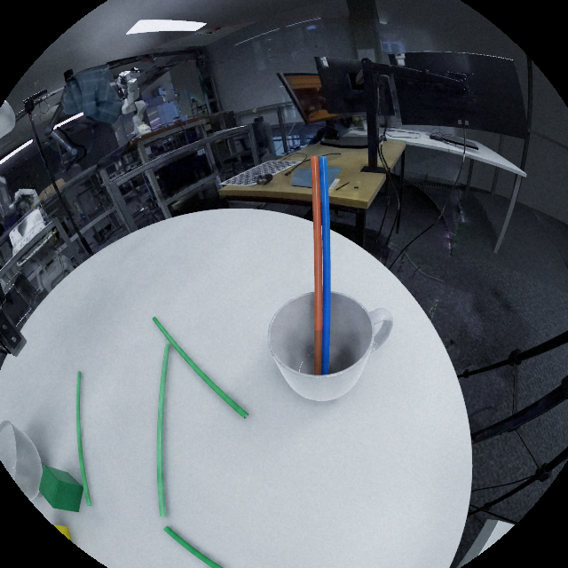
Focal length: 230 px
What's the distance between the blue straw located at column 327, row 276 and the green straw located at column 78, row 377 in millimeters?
457mm.
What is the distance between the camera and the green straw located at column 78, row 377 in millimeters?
276mm.
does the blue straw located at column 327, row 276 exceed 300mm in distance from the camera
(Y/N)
N.
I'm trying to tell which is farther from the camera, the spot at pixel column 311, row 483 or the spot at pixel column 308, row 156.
The spot at pixel column 308, row 156.
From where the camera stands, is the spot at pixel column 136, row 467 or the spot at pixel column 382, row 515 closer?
The spot at pixel column 382, row 515.
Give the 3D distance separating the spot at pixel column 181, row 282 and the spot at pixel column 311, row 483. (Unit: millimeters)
406mm.
